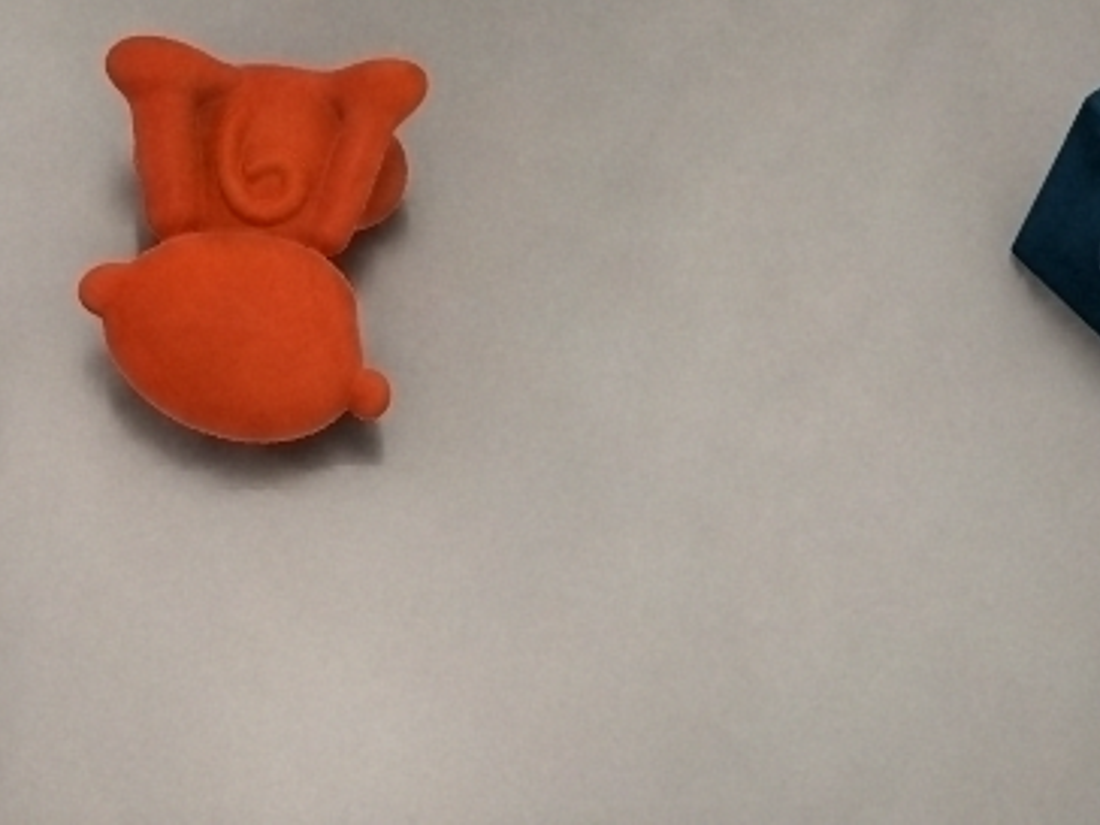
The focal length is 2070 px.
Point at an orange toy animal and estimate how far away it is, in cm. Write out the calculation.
Position in the image: (255, 261)
Edge pixels: (223, 437), (268, 64)
Apparent size = √((268 − 223)² + (437 − 64)²) = 376 px
Real size ≈ 7.9 cm
Distance from the camera = focal length × real size / apparent size = 2070 × 7.9 / 376 = 43.5 cm
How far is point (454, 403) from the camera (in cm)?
43.0
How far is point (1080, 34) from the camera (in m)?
0.497
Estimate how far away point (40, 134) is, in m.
0.465
